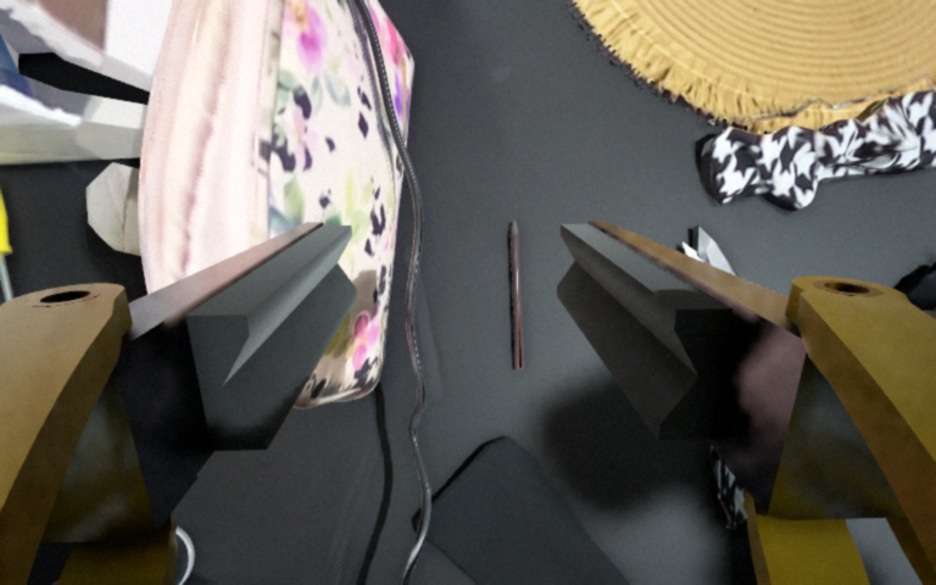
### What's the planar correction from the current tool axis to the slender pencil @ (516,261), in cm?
The in-plane displacement from the gripper axis to the slender pencil @ (516,261) amounts to 4 cm right and 4 cm down.

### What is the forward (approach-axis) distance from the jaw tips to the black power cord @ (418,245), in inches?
Looks like 4 in.

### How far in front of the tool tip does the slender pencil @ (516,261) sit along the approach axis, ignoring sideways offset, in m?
Looks like 0.16 m.

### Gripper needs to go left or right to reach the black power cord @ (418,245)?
The black power cord @ (418,245)? left.

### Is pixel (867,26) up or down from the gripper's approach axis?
For pointing at pixel (867,26), the required vertical shift in the tool frame is up.

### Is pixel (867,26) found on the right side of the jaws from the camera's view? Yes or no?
yes

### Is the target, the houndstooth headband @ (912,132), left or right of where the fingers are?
Right!

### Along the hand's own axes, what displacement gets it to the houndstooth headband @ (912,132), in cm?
It's 29 cm right, 4 cm up and 17 cm forward in the gripper's frame.

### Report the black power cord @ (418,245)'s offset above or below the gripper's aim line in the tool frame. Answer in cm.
In the end effector's frame, the vertical correction needed to align with the black power cord @ (418,245) is 2 cm down.

